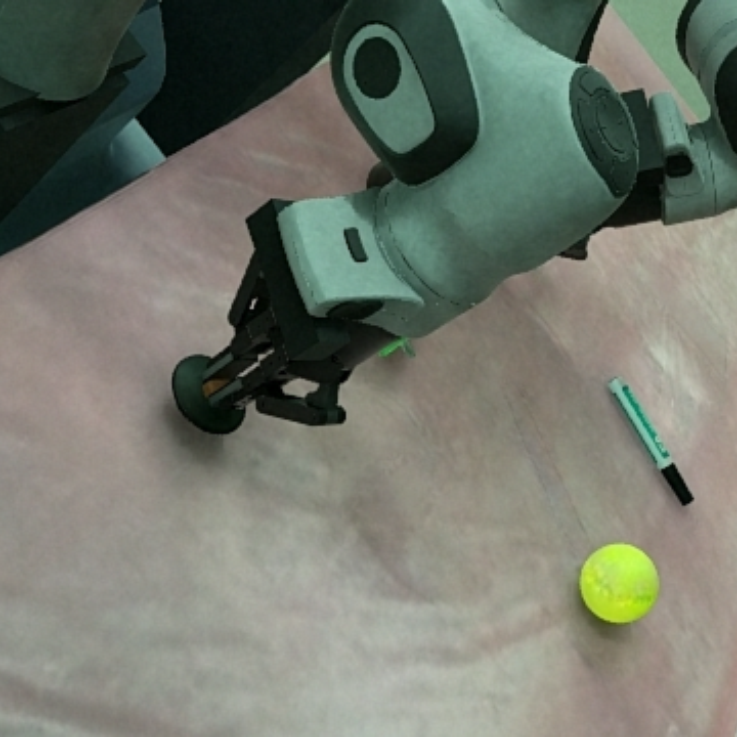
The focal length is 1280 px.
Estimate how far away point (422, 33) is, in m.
0.666
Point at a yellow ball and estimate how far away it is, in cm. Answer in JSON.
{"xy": [619, 596], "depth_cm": 107.2}
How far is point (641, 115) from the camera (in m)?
1.134
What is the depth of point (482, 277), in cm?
71.9
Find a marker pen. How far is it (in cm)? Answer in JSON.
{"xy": [660, 457], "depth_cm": 129.0}
